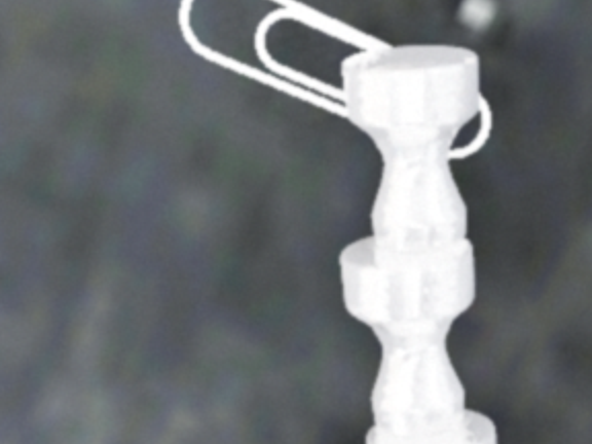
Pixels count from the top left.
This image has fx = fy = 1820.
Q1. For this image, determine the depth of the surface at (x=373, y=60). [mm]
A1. 146 mm

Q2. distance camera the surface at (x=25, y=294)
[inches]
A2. 7.0 in

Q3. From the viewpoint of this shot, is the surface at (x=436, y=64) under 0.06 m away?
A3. nope

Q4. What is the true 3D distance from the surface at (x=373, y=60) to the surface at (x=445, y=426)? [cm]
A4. 3.1 cm

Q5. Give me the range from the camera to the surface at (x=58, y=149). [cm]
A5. 17.4 cm

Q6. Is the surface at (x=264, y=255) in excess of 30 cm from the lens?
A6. nope

